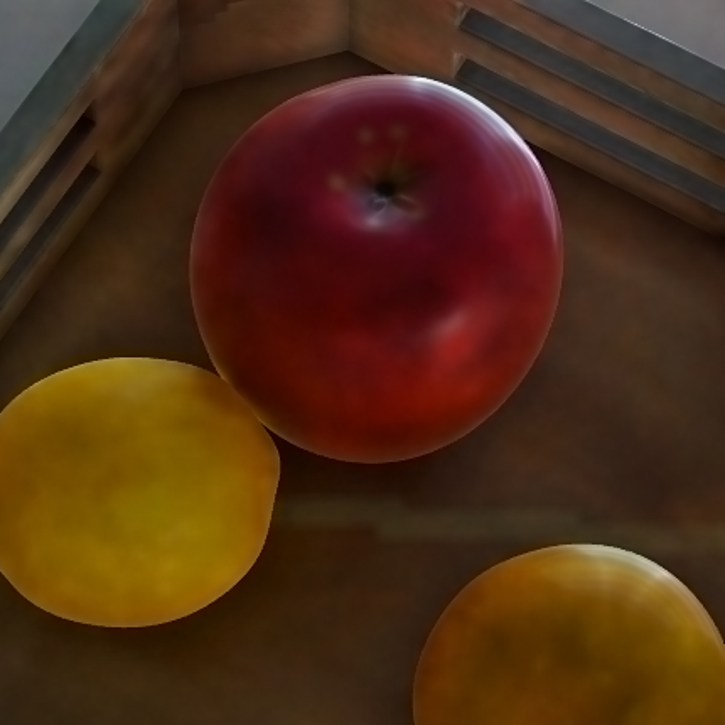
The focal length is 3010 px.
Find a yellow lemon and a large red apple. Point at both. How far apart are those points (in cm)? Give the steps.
Yellow lemon: at (135, 444), depth ≈ 58.6 cm
Large red apple: at (420, 218), depth ≈ 58.8 cm
Difference across the image ≈ 7.1 cm
Depth difference = 58.8 - 58.6 = 0.2 cm
Straight-line distance = √(difference across the image² + depth difference²) = √(7.1² + 0.2²) = 7.1 cm
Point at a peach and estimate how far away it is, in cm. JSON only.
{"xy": [585, 688], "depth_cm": 56.2}
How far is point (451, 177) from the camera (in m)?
0.59
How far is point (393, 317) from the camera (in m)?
0.58
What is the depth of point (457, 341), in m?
0.59
